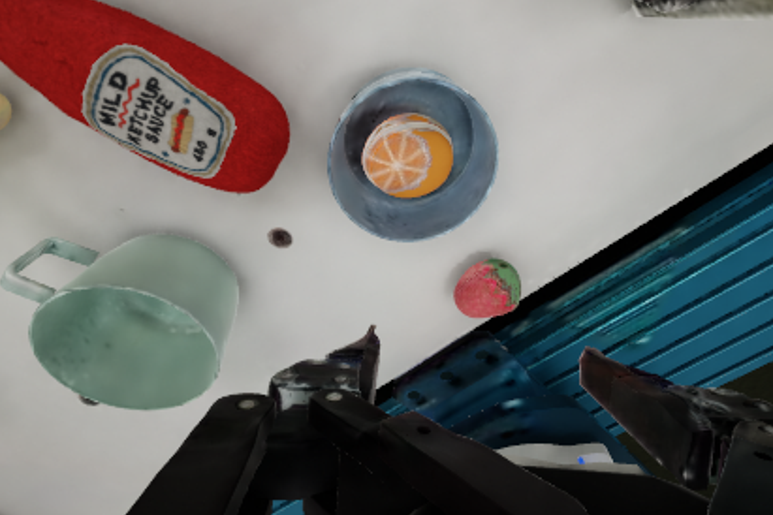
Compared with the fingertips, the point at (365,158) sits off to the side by 2.3 inches to the left.
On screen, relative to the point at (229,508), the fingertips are higher.
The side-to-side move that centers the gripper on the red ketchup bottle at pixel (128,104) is 7.2 inches to the left.
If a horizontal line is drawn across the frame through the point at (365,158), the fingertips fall below it.
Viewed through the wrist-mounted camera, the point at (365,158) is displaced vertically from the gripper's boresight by 4.0 inches up.
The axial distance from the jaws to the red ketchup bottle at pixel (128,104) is 1.2 inches.
